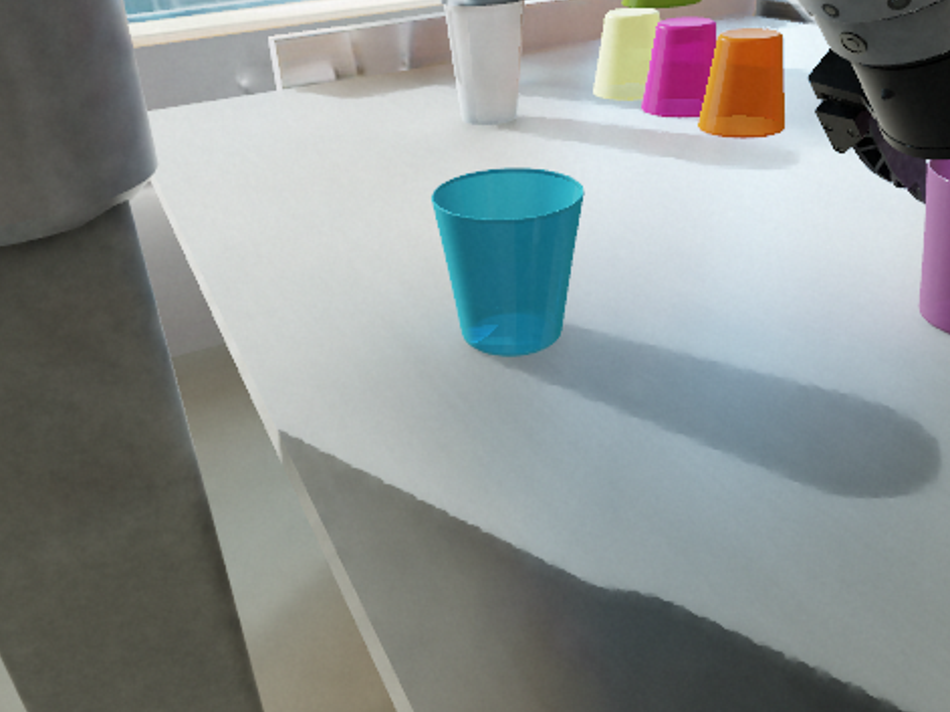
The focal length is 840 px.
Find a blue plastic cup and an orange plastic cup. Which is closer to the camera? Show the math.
Blue plastic cup: pixel (499, 245), depth: about 39.8 cm
Orange plastic cup: pixel (745, 81), depth: about 72.4 cm
Compare the depths: 39.8 < 72.4
Closer: blue plastic cup
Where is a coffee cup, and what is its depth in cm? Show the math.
Position in the image: (485, 97)
Opposite edges: (452, 49), (521, 49)
Apparent size = 521 - 452 = 69 px
True size: about 6.7 cm
Depth = focal length * true size / apparent size = 840 * 6.7 / 69 = 81.6 cm
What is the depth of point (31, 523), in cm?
33.4
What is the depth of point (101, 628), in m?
0.370
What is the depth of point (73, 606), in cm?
35.9
